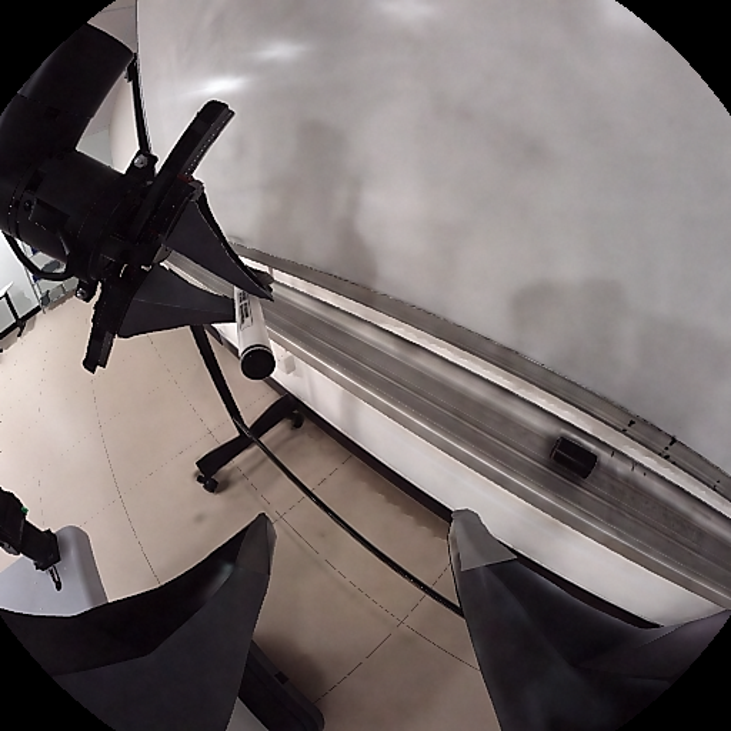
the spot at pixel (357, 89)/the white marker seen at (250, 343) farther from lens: The spot at pixel (357, 89).
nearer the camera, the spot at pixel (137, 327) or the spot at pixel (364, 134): The spot at pixel (137, 327).
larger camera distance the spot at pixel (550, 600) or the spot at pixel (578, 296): The spot at pixel (578, 296).
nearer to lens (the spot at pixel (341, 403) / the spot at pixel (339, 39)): The spot at pixel (339, 39).
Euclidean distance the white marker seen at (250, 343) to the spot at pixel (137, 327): 7.0cm.
